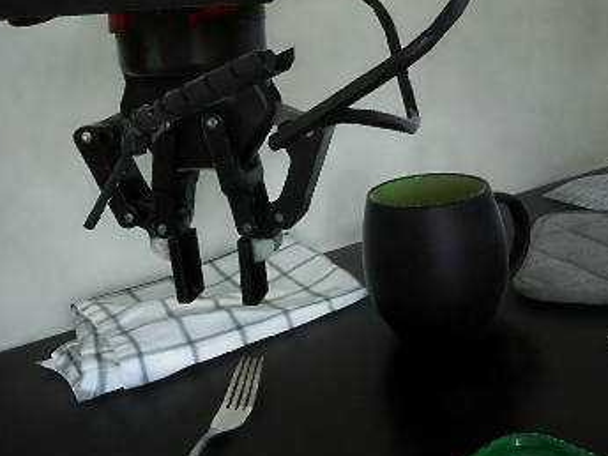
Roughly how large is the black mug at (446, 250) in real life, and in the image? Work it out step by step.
Real size ~ 13.2 cm
Endpoints: (446, 173), (446, 348)
Size in the image = 348 - 173 = 175 px
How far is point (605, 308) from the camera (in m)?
0.540
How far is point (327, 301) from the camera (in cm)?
58.6
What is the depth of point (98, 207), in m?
0.267
